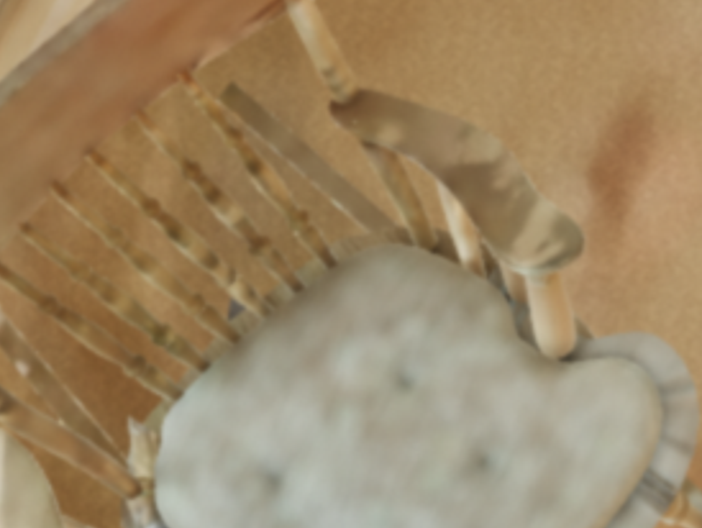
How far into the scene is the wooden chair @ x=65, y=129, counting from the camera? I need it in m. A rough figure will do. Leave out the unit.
4.2
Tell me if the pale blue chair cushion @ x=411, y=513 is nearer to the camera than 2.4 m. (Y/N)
N
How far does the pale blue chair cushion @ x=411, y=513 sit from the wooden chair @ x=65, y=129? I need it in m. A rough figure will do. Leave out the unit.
0.5
